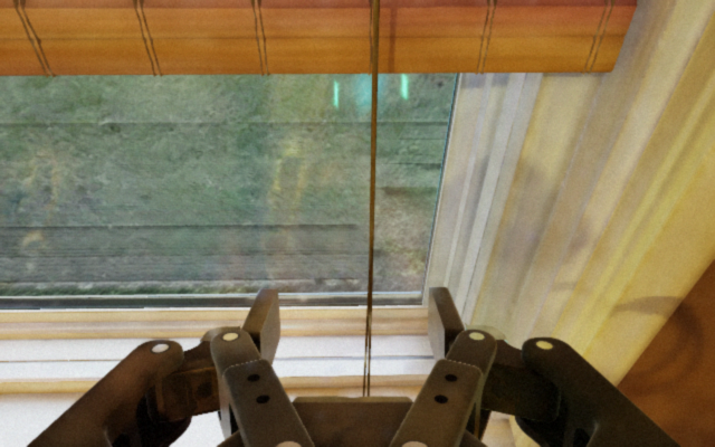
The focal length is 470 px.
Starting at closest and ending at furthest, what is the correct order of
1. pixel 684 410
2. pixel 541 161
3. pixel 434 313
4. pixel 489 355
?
pixel 489 355
pixel 434 313
pixel 541 161
pixel 684 410

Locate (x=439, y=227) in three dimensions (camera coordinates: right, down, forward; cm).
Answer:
(6.9, 0.3, 39.7)

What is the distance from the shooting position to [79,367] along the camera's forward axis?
1.457 feet

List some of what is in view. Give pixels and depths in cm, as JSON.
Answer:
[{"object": "thin vertical cord", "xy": [374, 38], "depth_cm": 15.6}]

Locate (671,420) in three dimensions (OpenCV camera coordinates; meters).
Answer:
(0.264, 0.166, 0.399)

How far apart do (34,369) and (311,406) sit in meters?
0.447

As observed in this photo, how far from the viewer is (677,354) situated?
32.8 centimetres

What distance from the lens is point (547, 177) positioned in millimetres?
287

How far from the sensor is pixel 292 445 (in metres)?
0.093

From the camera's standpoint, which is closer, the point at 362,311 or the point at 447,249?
the point at 447,249

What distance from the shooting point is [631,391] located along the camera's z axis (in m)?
0.363

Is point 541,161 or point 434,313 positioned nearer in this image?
point 434,313

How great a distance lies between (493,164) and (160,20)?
0.722 ft

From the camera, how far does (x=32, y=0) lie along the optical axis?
0.669ft

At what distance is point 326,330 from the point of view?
0.465 metres

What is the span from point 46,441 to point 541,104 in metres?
0.250

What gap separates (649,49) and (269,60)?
0.168 meters

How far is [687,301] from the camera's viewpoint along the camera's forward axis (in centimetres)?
28.7
